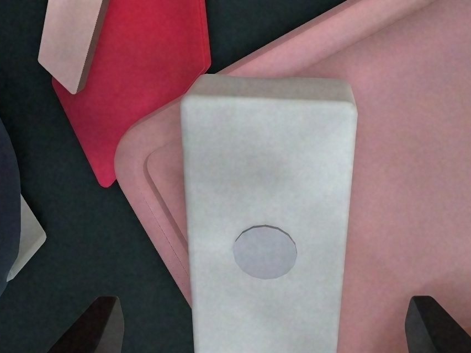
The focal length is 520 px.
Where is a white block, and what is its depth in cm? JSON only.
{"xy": [259, 285], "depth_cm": 13.3}
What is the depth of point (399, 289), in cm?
15.7
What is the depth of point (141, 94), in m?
0.14
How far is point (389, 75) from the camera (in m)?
0.13
